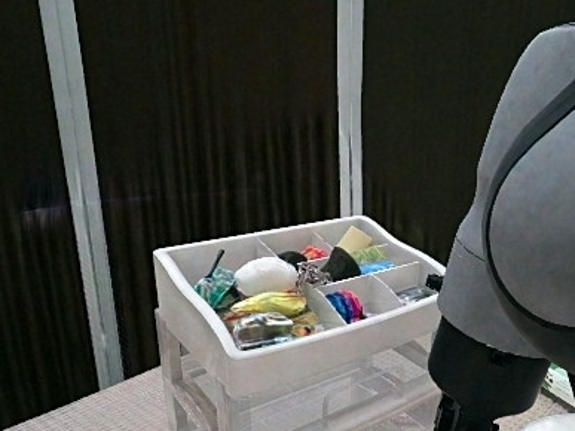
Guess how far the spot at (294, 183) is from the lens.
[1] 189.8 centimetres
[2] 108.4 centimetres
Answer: 2
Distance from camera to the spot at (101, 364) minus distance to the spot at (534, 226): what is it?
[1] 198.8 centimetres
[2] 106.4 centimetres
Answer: 2
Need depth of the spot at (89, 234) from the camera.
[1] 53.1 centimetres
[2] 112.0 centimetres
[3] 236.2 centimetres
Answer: 2
